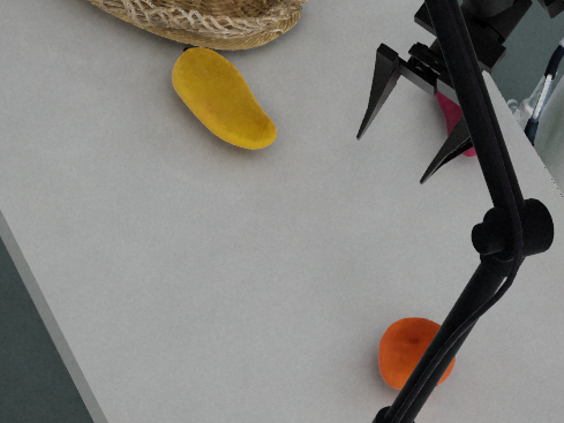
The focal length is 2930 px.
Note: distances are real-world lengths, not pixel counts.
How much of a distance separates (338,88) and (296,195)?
16.0 cm

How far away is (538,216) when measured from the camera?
2178 mm

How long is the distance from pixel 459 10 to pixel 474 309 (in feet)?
0.83

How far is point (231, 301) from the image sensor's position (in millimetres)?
2859

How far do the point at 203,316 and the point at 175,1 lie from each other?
1.272 ft

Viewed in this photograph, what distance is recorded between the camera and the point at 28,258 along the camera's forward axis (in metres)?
2.81

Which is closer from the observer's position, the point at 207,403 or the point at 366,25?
the point at 207,403

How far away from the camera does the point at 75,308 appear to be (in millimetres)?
2796

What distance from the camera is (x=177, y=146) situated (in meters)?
2.95

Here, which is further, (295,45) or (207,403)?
(295,45)

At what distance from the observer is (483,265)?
2.21m

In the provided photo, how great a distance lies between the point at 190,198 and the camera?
291.9 centimetres

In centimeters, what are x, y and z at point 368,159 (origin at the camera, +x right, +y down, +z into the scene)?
(8.9, -5.4, 302.3)

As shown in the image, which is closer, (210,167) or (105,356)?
(105,356)

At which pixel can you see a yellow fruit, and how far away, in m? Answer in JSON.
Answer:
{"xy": [219, 103], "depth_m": 2.945}

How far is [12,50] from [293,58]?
306 mm

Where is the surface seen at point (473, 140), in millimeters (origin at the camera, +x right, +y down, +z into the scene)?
(141, -53, 2162)

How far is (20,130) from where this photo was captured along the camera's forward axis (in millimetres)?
2903
